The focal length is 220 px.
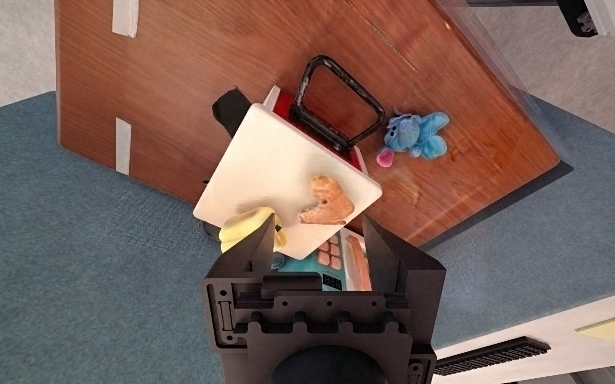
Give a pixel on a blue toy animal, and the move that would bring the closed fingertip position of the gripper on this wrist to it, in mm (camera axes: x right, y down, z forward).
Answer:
(417, 133), offset (109, -87, 45)

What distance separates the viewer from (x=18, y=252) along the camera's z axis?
0.221 metres

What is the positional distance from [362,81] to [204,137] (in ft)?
0.685

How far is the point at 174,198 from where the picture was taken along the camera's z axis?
0.361 meters

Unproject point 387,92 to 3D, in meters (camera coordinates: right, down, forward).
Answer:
(0.093, -0.115, 0.254)

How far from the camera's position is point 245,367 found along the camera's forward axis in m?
0.135

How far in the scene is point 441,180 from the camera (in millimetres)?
334

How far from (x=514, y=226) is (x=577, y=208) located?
73 millimetres

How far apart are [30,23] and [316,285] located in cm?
129.3

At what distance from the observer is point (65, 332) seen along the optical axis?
207 millimetres

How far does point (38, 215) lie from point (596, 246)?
2.239ft

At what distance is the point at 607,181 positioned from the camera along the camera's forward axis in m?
0.292

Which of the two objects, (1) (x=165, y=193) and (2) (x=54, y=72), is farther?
(2) (x=54, y=72)

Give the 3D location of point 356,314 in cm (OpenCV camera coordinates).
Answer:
(2.2, 5.6, 10.0)

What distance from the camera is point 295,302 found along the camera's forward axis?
9.8cm

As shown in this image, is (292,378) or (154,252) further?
(154,252)

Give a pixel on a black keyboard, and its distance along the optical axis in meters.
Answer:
(453, 364), 0.701 meters

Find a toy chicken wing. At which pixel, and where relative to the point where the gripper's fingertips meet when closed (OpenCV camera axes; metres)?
[332,212], offset (0.013, -0.004, 0.015)

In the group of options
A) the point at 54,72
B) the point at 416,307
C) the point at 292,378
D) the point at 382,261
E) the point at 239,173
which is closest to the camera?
the point at 292,378

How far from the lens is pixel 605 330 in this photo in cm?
53.9
